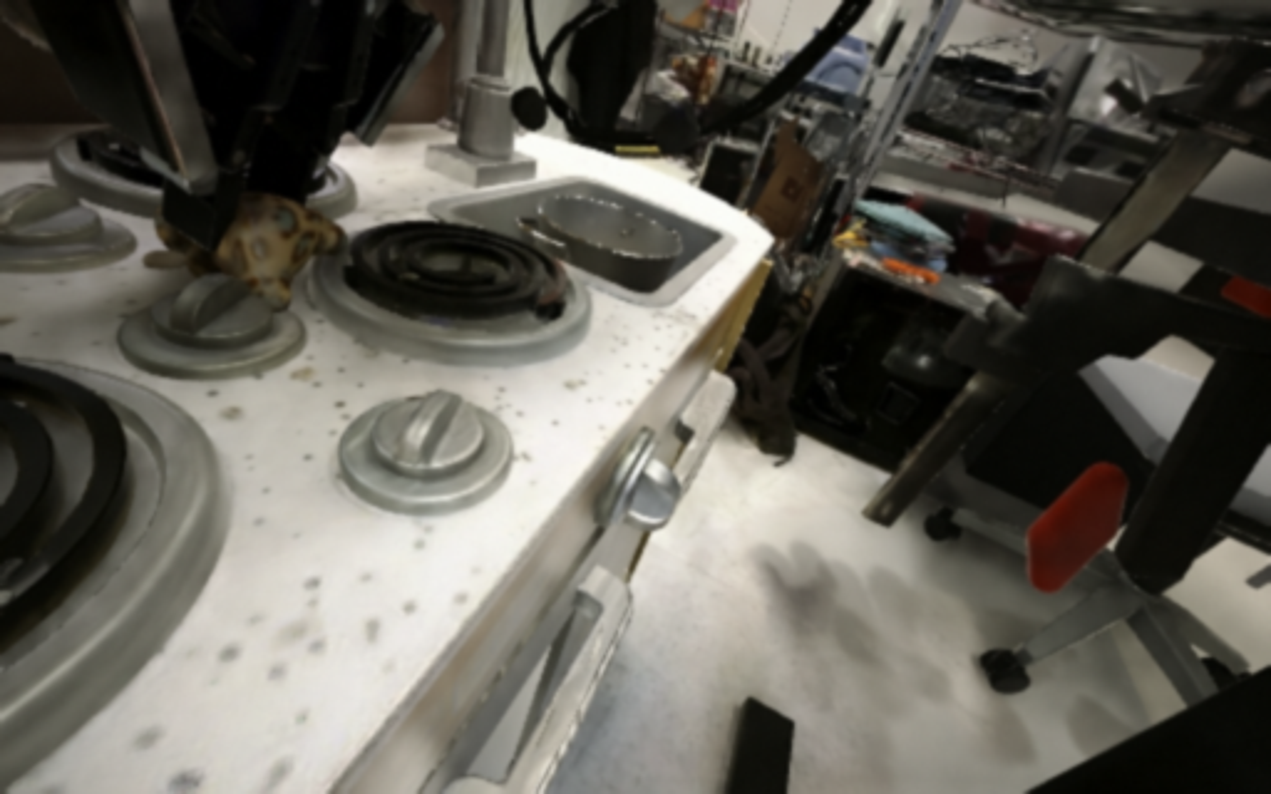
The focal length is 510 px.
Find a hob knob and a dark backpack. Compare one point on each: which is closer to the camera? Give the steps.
Hob knob: pixel (179, 313), depth ≈ 16.6 cm
Dark backpack: pixel (758, 375), depth ≈ 117.6 cm
Depths: 16.6 < 117.6
Answer: hob knob
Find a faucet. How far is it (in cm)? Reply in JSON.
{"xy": [490, 13], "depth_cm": 37.8}
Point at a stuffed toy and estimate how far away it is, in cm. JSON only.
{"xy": [274, 249], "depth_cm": 19.1}
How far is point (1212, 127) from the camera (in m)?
0.18
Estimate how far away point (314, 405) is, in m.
0.17
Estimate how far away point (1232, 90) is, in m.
0.18
